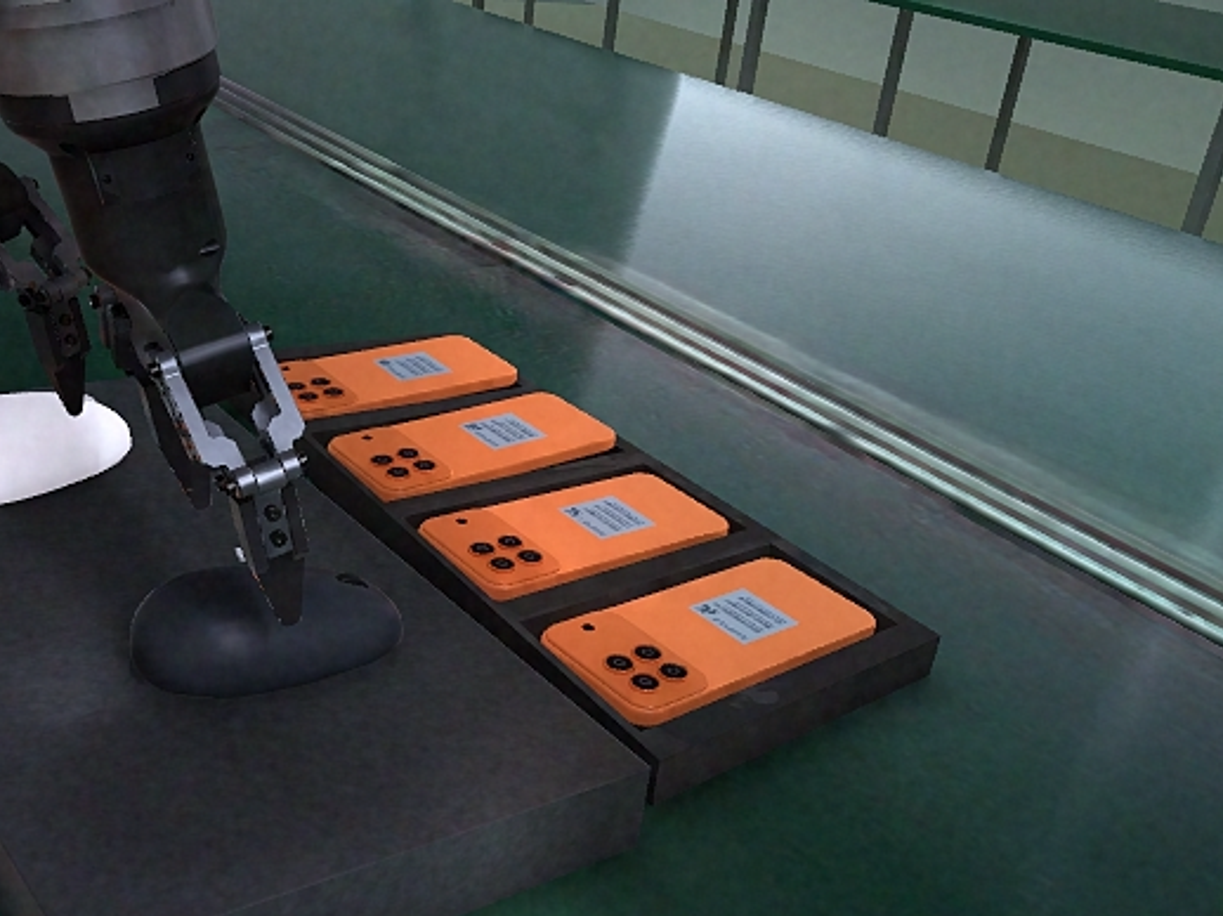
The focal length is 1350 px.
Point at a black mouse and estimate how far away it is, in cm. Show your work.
Location: (194, 638)
Endpoints: (130, 631), (403, 631)
Apparent span = 403 - 130 = 273 px
Physical span ~ 10.9 cm
Distance = focal length * physical span / apparent span = 1350 * 10.9 / 273 = 53.9 cm
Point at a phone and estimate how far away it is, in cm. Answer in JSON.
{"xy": [511, 447], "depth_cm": 78.6}
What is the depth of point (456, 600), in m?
0.659
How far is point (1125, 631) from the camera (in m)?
0.731
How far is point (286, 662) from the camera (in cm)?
52.9
